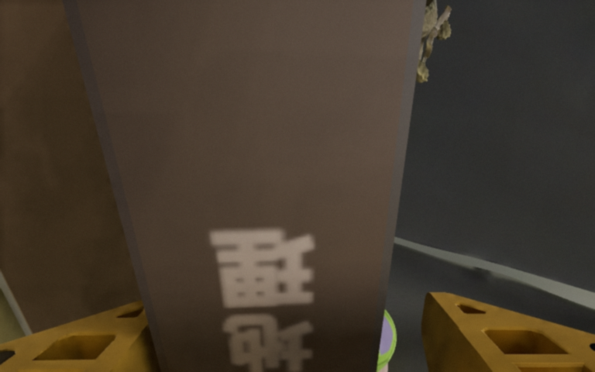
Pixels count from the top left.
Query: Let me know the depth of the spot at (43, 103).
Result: 13.5cm.
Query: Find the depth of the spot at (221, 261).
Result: 6.5cm.
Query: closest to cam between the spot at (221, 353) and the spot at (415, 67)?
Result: The spot at (415, 67).
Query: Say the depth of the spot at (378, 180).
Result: 5.9cm.
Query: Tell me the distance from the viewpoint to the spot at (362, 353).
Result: 7.8cm.
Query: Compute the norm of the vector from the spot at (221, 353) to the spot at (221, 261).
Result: 2.2cm.
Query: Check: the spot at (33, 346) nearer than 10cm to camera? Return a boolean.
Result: True
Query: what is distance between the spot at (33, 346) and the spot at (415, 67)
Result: 8.0cm.
